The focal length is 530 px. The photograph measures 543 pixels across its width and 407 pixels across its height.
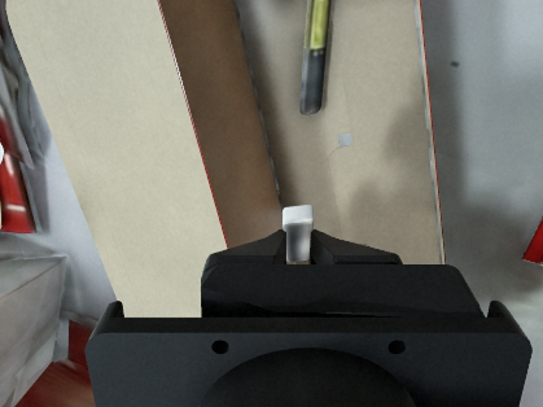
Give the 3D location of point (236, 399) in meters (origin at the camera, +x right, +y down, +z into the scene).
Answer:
(-0.007, 0.042, 0.111)

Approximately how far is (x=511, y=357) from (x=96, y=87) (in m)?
0.209

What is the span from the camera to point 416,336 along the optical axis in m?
0.117

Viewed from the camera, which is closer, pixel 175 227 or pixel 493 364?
pixel 493 364

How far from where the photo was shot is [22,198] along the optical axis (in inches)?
14.49

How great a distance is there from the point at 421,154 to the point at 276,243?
0.157 meters

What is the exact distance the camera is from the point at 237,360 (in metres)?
0.121

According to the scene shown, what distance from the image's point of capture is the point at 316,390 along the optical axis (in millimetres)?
107

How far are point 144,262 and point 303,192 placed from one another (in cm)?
10.4

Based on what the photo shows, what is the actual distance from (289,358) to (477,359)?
0.142 feet

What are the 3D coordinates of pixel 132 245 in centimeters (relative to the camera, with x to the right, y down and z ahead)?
(-7.7, 2.3, 29.3)

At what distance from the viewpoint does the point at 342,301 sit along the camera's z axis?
131 mm

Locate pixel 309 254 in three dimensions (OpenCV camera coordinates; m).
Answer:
(0.016, 0.022, 0.220)

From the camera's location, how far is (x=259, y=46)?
29.3cm

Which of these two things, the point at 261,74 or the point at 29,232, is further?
the point at 29,232

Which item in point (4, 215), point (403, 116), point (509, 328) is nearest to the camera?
point (509, 328)

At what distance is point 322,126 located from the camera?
30.5 cm

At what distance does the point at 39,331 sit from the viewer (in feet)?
1.286

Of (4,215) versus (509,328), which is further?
(4,215)

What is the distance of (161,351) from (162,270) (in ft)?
0.552

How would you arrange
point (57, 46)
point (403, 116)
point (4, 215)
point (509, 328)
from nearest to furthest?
1. point (509, 328)
2. point (57, 46)
3. point (403, 116)
4. point (4, 215)

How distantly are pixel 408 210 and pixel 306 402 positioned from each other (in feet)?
0.743

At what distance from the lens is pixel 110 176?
27.6 centimetres
